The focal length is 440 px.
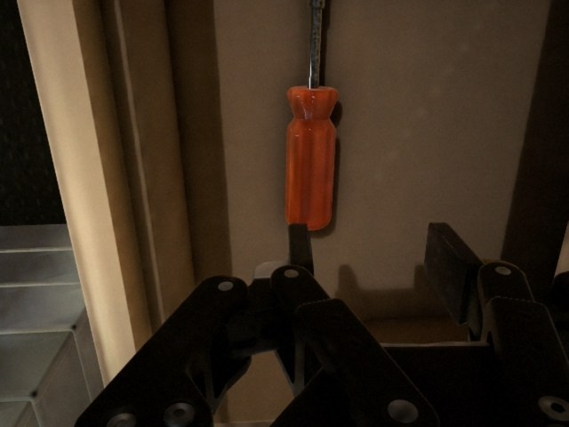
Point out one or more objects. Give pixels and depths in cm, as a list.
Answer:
- screwdriver [303, 174]: 26.5 cm

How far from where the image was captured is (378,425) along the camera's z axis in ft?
0.226

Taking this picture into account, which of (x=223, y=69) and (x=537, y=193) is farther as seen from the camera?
(x=537, y=193)

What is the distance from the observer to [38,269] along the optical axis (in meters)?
0.450

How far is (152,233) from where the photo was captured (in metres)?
0.206

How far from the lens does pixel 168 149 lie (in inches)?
9.70

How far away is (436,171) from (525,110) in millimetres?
68

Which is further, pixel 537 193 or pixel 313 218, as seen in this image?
pixel 537 193

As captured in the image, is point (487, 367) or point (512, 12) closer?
point (487, 367)

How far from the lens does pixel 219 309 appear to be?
110 millimetres

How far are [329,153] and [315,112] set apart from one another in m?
0.027

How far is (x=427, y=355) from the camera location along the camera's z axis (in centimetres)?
9.4

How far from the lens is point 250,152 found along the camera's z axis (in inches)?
11.28

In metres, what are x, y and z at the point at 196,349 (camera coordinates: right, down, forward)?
(-0.019, 0.030, 0.096)

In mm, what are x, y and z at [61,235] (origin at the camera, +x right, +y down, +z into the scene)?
(-268, 26, 525)

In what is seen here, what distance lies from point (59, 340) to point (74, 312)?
1.45 inches

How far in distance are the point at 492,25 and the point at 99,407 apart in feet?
0.943

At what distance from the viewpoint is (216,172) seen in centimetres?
29.0
